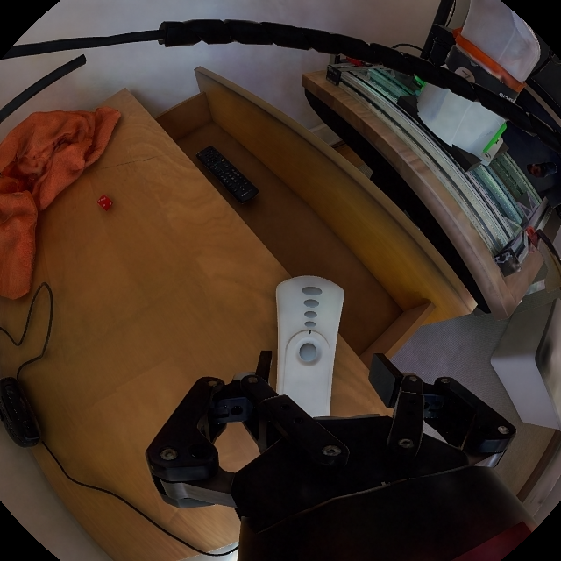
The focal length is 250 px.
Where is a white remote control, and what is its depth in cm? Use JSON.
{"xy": [310, 329], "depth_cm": 19.4}
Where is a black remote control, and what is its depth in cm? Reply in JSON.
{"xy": [237, 188], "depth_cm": 49.3}
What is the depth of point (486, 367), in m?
0.91
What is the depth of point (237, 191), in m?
0.49
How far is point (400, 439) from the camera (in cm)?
6.3
